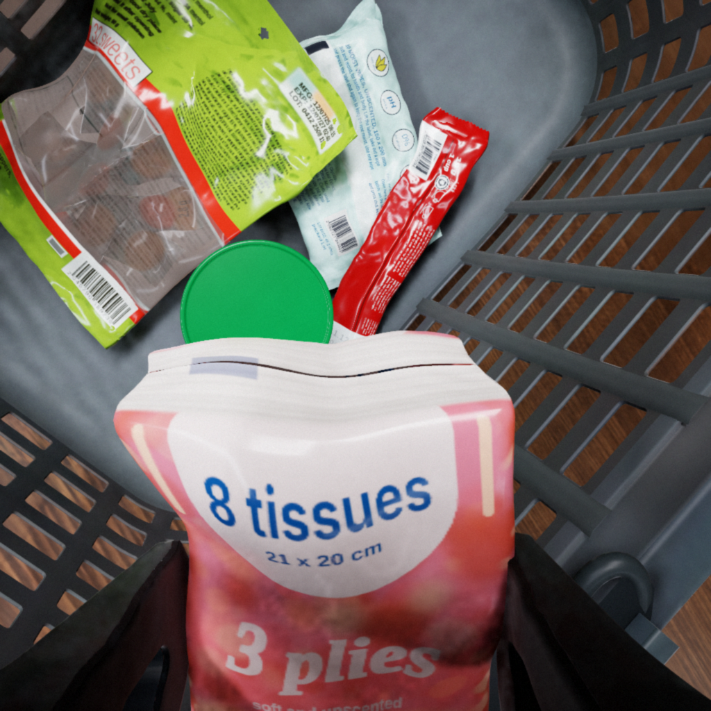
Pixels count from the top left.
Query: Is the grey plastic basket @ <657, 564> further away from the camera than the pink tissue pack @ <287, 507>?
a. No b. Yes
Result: b. Yes
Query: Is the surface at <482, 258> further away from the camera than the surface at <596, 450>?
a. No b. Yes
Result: a. No
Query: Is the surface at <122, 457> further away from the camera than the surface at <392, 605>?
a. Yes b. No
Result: a. Yes
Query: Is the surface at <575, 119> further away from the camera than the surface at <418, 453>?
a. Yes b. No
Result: a. Yes
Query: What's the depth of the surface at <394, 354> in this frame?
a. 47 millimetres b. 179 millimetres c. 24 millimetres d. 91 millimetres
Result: d. 91 millimetres
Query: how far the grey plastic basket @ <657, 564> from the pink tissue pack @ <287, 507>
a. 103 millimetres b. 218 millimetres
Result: a. 103 millimetres
